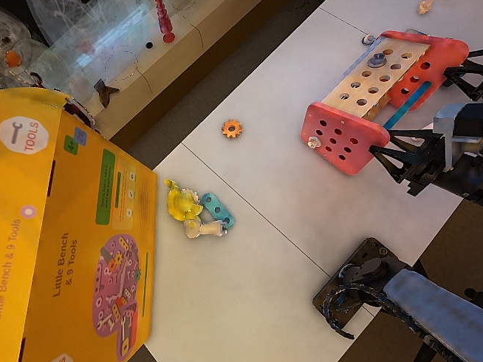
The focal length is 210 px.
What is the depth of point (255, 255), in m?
0.492
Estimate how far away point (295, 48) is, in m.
0.613
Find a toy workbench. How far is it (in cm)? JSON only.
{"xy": [348, 114], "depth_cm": 38.7}
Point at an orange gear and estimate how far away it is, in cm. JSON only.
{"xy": [227, 124], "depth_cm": 56.7}
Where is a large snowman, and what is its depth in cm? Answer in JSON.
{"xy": [63, 2], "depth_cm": 74.6}
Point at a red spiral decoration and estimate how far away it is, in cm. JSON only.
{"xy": [162, 12], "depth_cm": 101.4}
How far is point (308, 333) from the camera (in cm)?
44.6
